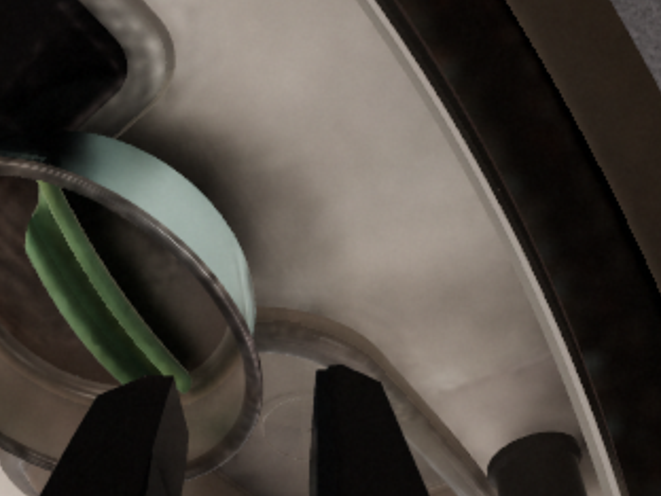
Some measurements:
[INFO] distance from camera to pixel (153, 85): 10.0 cm.
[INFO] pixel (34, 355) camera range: 14.1 cm.
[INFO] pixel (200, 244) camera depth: 9.7 cm.
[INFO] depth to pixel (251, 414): 10.8 cm.
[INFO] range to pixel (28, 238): 10.4 cm.
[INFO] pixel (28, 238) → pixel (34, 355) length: 5.6 cm.
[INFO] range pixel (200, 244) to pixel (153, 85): 3.5 cm.
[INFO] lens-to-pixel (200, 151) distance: 11.3 cm.
